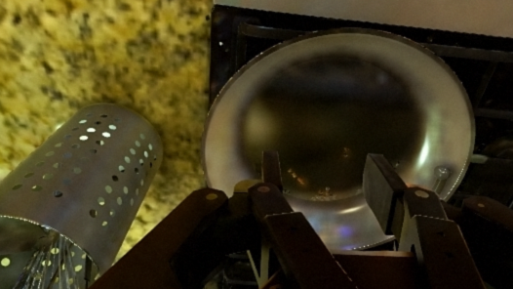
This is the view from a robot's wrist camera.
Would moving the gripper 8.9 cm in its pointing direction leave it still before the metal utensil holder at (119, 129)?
Yes.
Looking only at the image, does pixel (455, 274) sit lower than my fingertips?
Yes.
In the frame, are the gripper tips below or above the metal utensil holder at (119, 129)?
Below.
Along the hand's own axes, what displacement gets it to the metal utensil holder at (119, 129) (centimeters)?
left by 18.5 / down by 4.2 / forward by 18.2
